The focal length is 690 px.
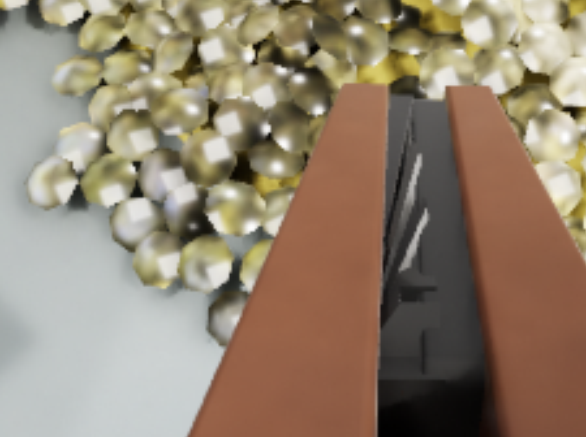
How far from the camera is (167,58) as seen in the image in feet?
0.550

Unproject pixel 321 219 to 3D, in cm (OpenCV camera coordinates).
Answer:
(0.2, 0.0, 4.2)

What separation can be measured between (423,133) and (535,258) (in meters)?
0.020

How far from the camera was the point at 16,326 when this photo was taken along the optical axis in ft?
0.534

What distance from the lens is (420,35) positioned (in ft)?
0.527

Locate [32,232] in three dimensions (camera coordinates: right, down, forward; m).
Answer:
(-0.059, 0.003, 0.169)

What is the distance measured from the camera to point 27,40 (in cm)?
18.6

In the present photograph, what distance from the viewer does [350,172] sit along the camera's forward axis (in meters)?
0.047

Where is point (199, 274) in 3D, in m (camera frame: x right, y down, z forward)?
(-0.019, 0.012, 0.148)

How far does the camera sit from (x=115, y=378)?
0.511ft

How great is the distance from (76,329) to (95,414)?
0.019 m

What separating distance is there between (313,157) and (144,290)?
0.118 m

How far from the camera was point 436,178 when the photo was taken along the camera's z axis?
4.8 cm

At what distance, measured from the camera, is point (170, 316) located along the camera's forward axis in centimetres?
15.8

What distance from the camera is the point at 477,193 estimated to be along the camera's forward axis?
0.044 m
